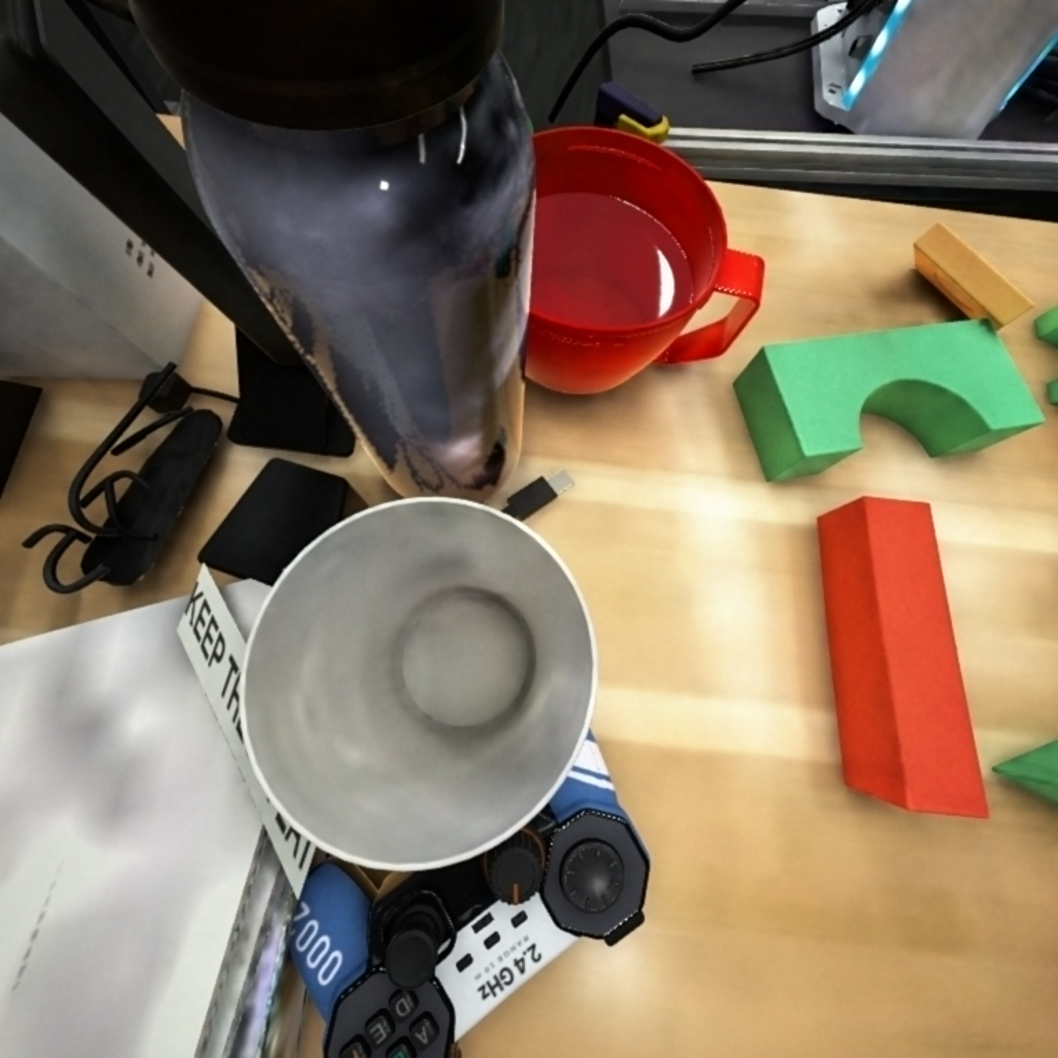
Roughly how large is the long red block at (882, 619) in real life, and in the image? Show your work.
Actual span ≈ 14.8 cm
Edges: (859, 497), (919, 812)
Span in pixels = √((919 − 859)² + (812 − 497)²) = 321 px
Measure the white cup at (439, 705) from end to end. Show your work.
Actual span ≈ 10.0 cm
Edges: (293, 559), (542, 808)
Span in pixels = √((542 − 293)² + (808 − 559)²) = 352 px
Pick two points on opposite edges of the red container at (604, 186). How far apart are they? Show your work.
Actual span ≈ 12.8 cm
Edges: (643, 367), (650, 140)
Span in pixels = √((650 − 643)² + (367 − 140)²) = 227 px
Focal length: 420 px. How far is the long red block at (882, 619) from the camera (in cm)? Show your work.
Distance = focal length × actual span / span in pixels = 420 × 14.8 / 321 = 19.4 cm
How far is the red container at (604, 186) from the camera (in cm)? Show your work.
Distance = focal length × actual span / span in pixels = 420 × 12.8 / 227 = 23.7 cm
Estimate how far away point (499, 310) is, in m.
0.13
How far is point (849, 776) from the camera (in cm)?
21.8
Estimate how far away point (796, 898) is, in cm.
20.6
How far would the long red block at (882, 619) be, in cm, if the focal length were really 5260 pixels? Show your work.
Distance = focal length × actual span / span in pixels = 5260 × 14.8 / 321 = 242.5 cm
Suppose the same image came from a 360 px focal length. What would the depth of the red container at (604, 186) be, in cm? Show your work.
Distance = focal length × actual span / span in pixels = 360 × 12.8 / 227 = 20.3 cm
